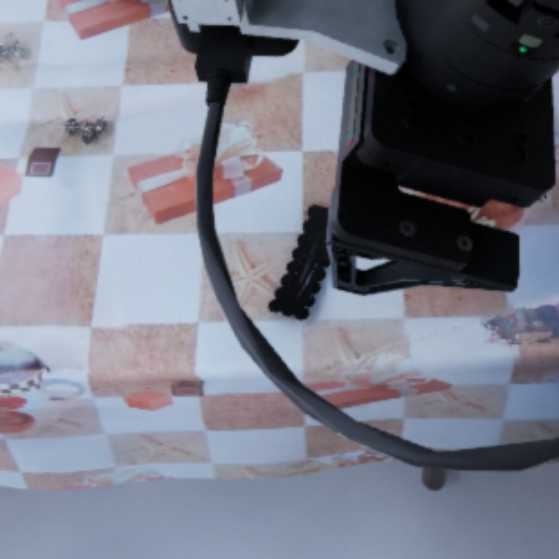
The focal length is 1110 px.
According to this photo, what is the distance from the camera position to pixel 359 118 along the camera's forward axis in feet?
1.134

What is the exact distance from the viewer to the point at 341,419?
0.278 meters

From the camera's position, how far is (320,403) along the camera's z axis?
281 millimetres

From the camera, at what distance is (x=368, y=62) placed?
0.341 metres

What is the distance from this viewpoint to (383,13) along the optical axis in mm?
345

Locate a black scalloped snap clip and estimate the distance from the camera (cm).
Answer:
(282,303), 71.8 cm

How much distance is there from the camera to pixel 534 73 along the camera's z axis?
1.095 feet

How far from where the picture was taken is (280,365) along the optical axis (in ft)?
0.949

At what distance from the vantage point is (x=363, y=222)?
13.67 inches
